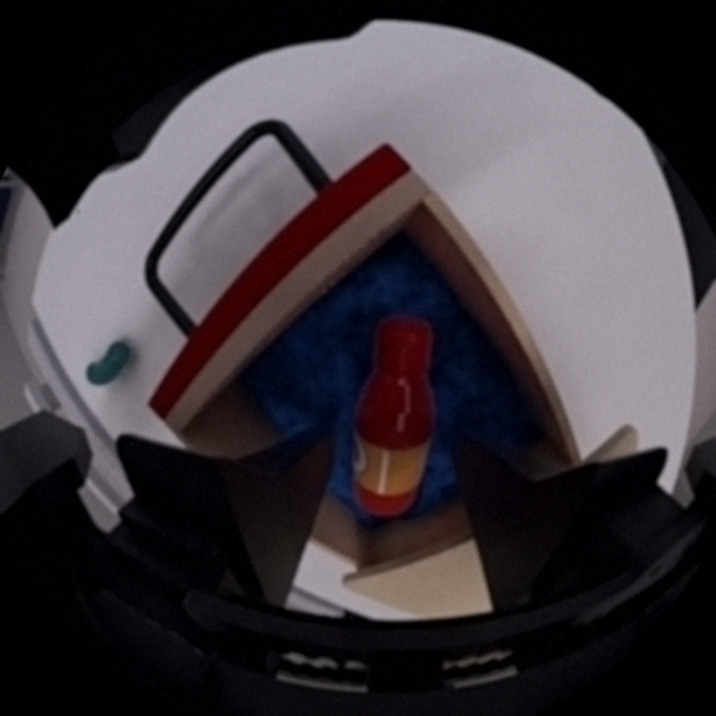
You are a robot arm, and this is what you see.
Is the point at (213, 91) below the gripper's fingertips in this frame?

no

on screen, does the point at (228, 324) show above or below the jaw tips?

above

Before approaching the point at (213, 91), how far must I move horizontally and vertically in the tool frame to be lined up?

left by 0.117 m / up by 0.208 m

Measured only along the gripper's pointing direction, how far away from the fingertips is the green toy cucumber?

about 0.036 m

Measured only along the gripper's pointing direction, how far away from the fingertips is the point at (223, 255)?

about 0.053 m

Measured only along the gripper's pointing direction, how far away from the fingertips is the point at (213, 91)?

about 0.036 m

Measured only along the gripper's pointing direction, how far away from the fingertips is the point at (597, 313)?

about 0.064 m

